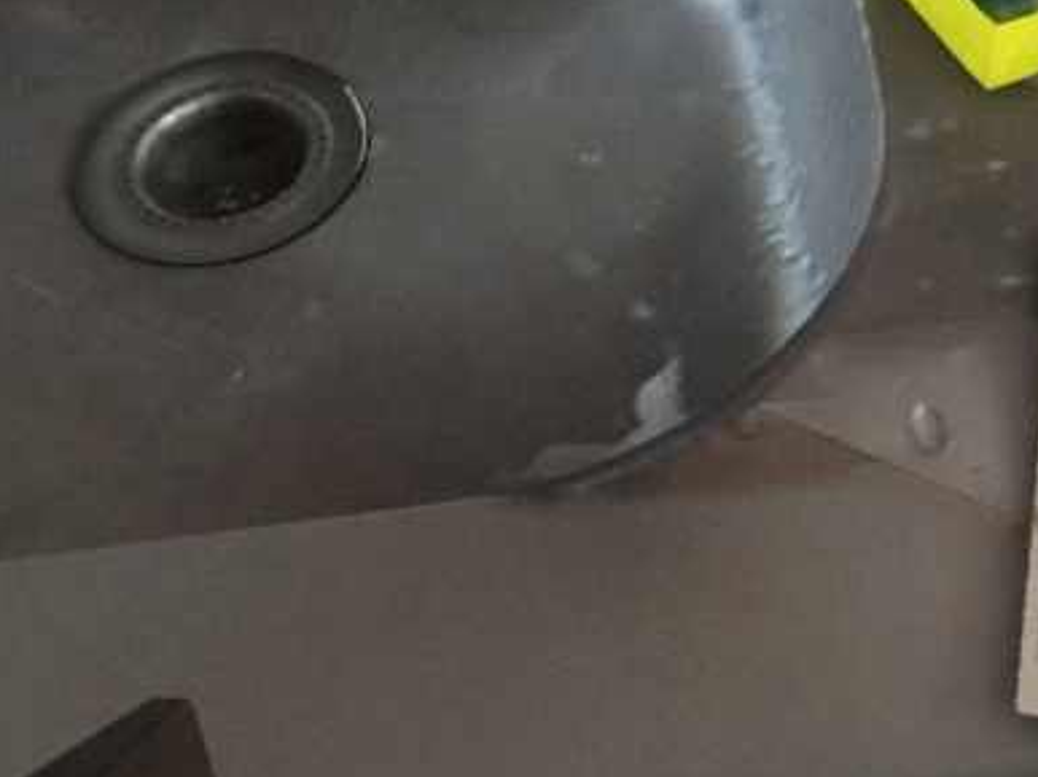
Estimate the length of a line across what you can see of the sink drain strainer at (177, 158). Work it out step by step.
True size ≈ 9.5 cm
Opposite edges: (78, 158), (363, 158)
Apparent size = 363 - 78 = 285 px
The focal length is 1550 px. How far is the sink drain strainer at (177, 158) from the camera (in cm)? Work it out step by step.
Distance from the camera = focal length · true size / apparent size = 1550 · 9.5 / 285 = 51.7 cm
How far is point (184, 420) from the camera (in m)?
0.45
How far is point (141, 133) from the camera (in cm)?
51.5
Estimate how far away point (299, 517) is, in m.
0.42
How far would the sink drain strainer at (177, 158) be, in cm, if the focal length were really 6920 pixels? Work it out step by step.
Distance from the camera = focal length · true size / apparent size = 6920 · 9.5 / 285 = 230.7 cm
